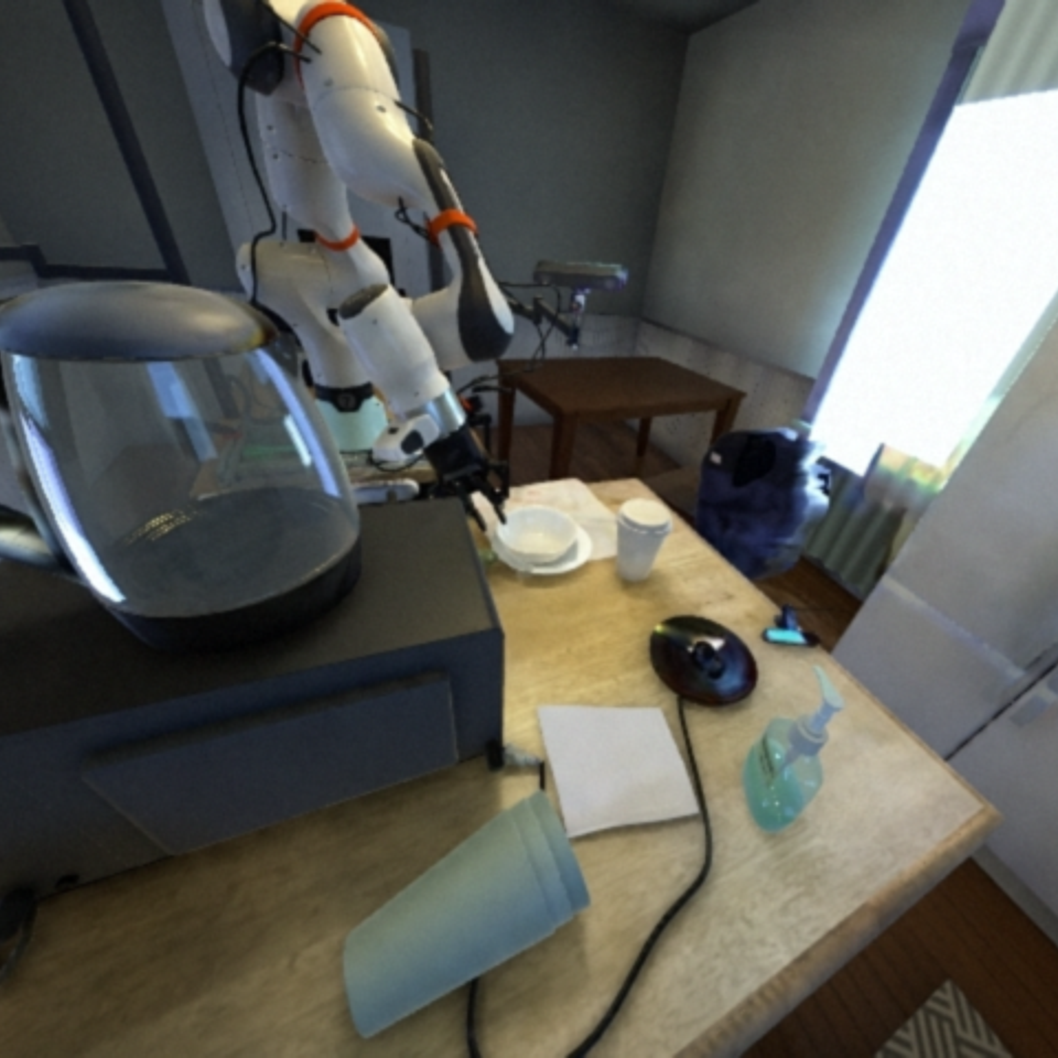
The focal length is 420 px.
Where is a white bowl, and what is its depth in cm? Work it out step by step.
Location: (527, 523)
Edge pixels: (495, 533), (577, 533)
Size in pixels = 577 − 495 = 82 px
True size ≈ 13.9 cm
Distance = focal length × true size ÷ size in pixels = 420 × 13.9 ÷ 82 = 71.2 cm
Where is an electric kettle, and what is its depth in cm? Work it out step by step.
Location: (206, 450)
Edge pixels: (120, 282), (120, 619)
Size in pixels = 619 − 282 = 337 px
True size ≈ 18.6 cm
Distance = focal length × true size ÷ size in pixels = 420 × 18.6 ÷ 337 = 23.2 cm
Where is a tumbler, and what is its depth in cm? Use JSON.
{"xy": [389, 968], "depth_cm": 27.1}
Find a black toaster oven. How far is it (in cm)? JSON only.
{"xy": [40, 739], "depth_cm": 23.7}
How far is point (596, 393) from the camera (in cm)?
210.8
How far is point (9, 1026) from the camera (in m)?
0.273
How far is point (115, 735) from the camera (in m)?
0.253
